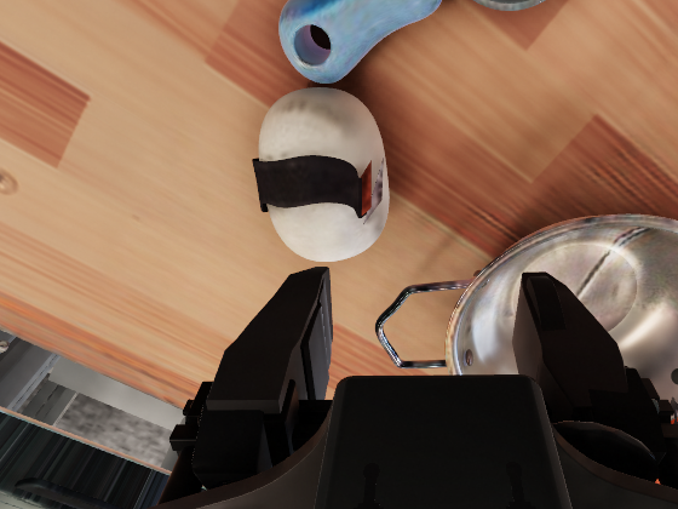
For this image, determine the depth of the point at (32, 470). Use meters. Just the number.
0.310
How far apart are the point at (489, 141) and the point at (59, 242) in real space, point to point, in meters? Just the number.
0.156
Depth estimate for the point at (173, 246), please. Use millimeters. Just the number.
202
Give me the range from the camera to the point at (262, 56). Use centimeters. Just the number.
16.3
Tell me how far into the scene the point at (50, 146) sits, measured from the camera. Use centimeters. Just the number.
18.7
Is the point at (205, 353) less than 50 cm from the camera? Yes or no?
yes
